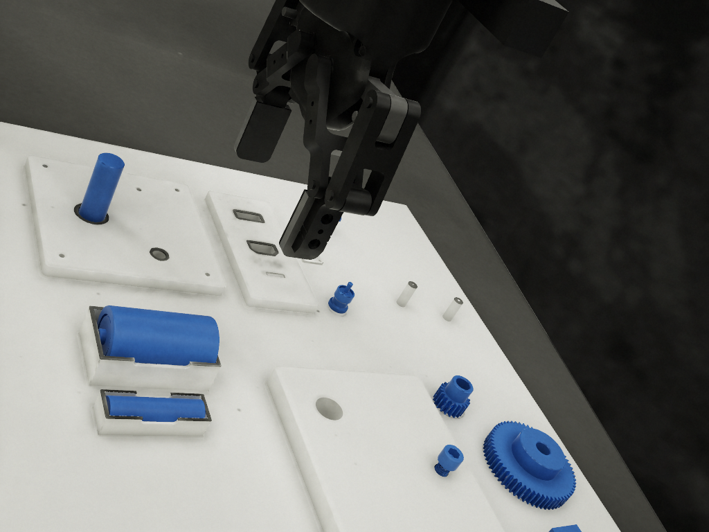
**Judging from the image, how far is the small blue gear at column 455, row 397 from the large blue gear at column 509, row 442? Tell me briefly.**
Around 4.4 centimeters, point to point.

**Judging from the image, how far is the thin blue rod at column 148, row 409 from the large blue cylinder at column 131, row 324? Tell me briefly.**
Around 4.5 centimeters, point to point.

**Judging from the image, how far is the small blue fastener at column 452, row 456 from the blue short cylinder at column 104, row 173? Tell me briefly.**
Around 26.2 centimeters, point to point.

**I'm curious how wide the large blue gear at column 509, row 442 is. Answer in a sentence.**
I'd put it at 6.1 centimeters.

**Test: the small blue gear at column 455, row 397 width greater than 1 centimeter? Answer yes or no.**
yes

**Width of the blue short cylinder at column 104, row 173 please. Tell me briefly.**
Approximately 1.6 centimeters.

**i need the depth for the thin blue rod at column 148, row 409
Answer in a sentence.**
It's roughly 41.8 centimeters from the lens.

